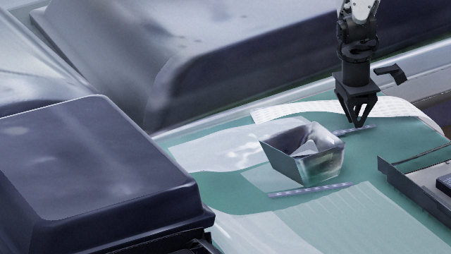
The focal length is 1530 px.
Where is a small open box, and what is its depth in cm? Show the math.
Pixel: (309, 174)
Endpoints: (271, 166), (345, 143)
Size in the image = sqrt((345 - 271)^2 + (166 - 143)^2) = 77 px
Actual size: about 15.2 cm
Distance from the camera = focal length * actual size / size in the image = 1530 * 15.2 / 77 = 302.0 cm
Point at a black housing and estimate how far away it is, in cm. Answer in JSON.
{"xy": [420, 186], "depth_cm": 285.6}
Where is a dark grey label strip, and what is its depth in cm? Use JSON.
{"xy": [336, 132], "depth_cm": 313.4}
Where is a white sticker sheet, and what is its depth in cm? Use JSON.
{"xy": [259, 113], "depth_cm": 321.7}
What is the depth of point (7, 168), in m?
2.76
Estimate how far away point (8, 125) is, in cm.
290.7
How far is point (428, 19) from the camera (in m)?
3.50
